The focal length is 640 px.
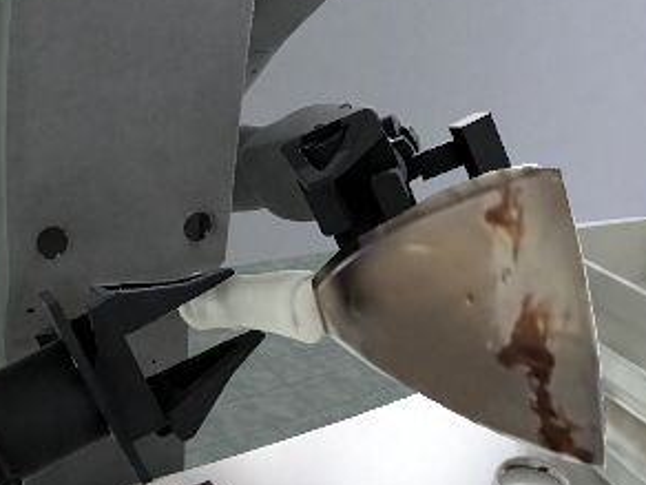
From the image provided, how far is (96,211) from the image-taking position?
1.446 feet

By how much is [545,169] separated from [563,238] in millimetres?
24

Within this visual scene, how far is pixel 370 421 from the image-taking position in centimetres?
68.7

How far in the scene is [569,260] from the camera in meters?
0.20

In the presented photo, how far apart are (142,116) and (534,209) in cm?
31.7

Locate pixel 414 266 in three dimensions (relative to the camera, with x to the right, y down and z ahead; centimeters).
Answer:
(3.6, 1.0, 24.9)

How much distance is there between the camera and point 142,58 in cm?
41.9

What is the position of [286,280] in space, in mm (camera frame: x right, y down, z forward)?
(-17, 18, 300)

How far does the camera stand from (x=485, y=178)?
0.21 metres

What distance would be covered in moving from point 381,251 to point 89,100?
0.26 m

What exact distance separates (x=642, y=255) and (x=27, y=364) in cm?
74.0

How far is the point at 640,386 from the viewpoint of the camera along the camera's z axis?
1.684 feet

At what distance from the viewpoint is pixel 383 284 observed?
10.41 inches

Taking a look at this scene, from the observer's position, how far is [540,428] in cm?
24.1

